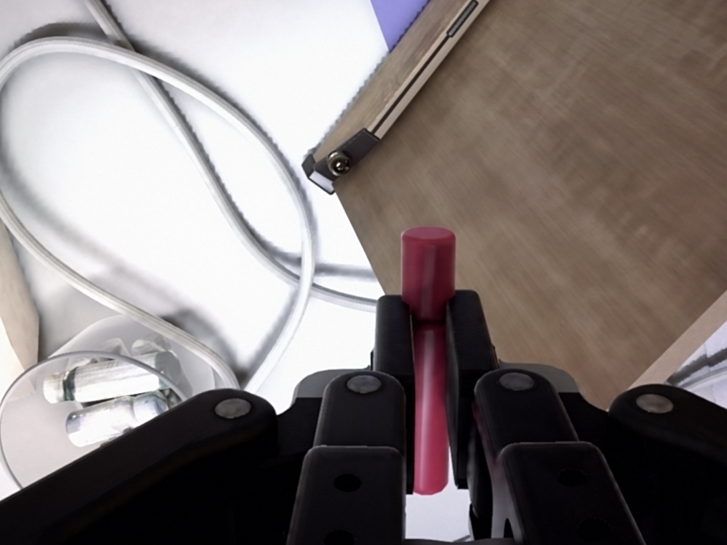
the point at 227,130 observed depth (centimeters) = 47
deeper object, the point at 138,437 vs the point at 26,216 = point at 26,216
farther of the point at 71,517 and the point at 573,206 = point at 573,206
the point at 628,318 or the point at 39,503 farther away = point at 628,318
